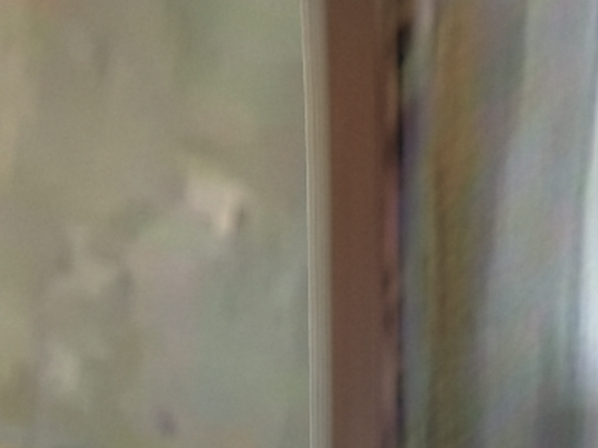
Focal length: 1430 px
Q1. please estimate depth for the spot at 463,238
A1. about 6.6 in

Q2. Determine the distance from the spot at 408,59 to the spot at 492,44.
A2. about 0.4 in

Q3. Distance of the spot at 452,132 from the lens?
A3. about 6.4 in

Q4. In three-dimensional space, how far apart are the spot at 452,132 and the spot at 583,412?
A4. about 1.6 in

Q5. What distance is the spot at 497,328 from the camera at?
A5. about 6.7 in

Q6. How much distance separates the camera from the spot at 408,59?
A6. about 6.3 in

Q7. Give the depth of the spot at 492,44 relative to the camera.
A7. about 6.2 in

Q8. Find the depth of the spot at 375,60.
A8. about 6.5 in

